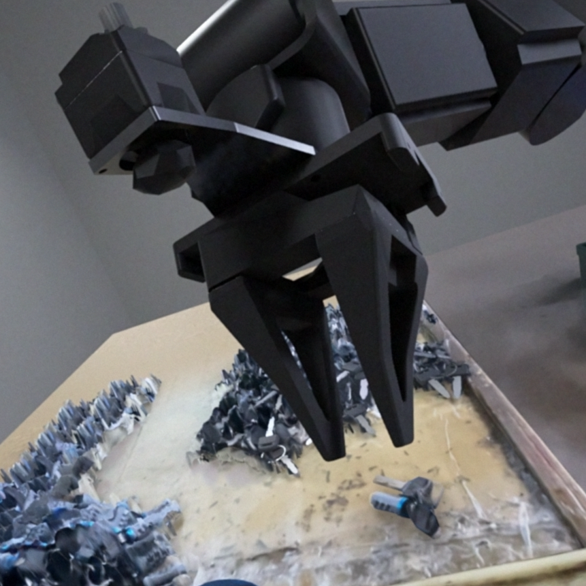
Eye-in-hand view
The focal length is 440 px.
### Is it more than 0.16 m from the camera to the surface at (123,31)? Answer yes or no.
no

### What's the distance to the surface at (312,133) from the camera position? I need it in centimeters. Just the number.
17.7

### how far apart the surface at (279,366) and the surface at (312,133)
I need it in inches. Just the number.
3.5

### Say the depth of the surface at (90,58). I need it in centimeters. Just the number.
10.7

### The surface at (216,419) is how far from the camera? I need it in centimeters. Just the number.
51.0

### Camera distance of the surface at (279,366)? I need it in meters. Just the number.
0.164

